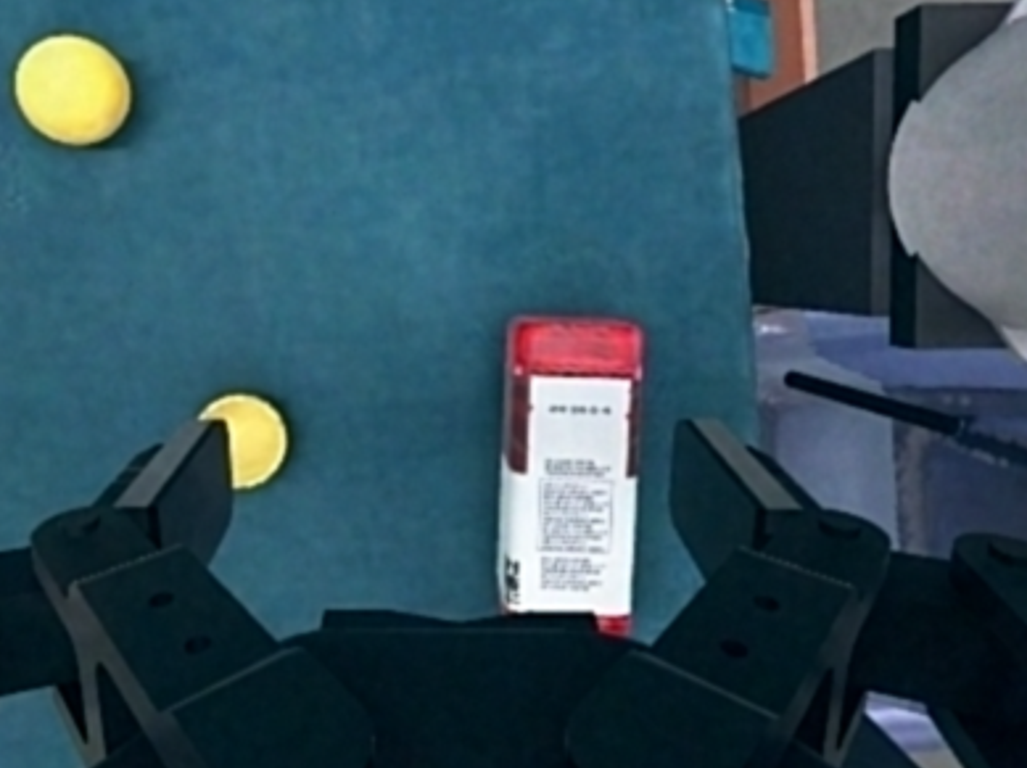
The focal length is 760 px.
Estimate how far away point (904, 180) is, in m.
0.372
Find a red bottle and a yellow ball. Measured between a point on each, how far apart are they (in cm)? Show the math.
Red bottle: at (574, 410), depth ≈ 34.2 cm
Yellow ball: at (64, 109), depth ≈ 35.3 cm
Gap across the image ≈ 27.3 cm
Depth gap = 35.3 - 34.2 = 1.1 cm
Total distance = sqrt(gap across the image^2 + depth gap^2) = sqrt(27.3^2 + 1.1^2) = 27.3 cm
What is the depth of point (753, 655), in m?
0.069
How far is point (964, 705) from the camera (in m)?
0.094
